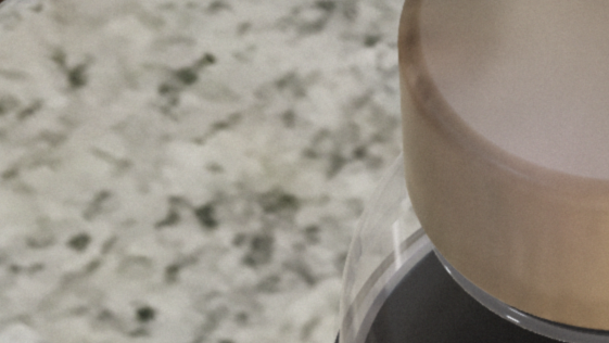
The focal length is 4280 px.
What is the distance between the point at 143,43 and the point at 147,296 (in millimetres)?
59

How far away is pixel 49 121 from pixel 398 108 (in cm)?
6.3

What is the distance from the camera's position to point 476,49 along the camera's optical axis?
0.461m

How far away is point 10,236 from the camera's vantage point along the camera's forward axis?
0.748 metres

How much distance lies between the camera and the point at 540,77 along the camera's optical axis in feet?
1.503

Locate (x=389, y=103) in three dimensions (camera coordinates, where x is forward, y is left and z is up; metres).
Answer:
(0.763, -0.015, 0.012)

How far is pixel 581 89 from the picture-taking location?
45.7cm

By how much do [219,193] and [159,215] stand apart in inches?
0.45

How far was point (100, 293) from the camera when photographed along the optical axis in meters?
0.738

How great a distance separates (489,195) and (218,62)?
32.0cm

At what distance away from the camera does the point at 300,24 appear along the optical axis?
2.549 ft

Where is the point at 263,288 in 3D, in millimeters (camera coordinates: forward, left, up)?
(737, 7, -20)

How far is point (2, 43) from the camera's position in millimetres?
778

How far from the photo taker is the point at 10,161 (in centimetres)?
75.9

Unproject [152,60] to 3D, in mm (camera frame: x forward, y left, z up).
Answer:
(773, 27, 20)

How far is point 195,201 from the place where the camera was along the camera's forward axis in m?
0.751

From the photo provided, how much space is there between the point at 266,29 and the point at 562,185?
331 millimetres
